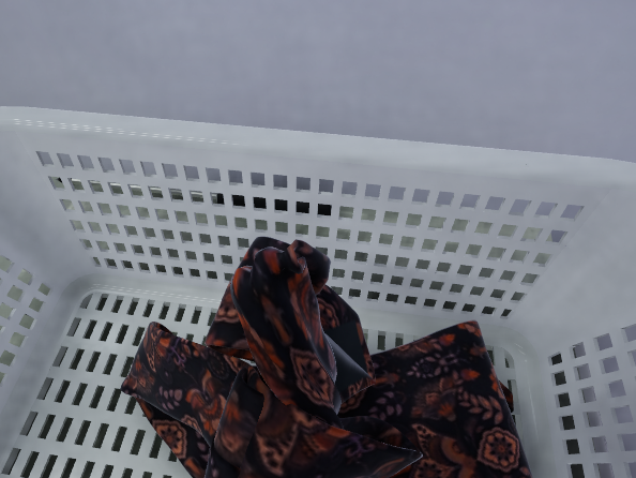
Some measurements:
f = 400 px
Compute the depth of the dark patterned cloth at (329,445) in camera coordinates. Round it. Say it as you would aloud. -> ten centimetres
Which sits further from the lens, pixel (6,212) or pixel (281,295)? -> pixel (6,212)
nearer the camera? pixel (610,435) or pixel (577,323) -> pixel (610,435)
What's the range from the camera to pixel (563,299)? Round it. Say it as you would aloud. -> twenty centimetres
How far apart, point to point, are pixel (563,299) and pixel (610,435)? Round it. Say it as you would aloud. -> six centimetres
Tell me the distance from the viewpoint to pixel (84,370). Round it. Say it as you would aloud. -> twenty-two centimetres
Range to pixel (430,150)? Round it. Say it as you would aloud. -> seventeen centimetres
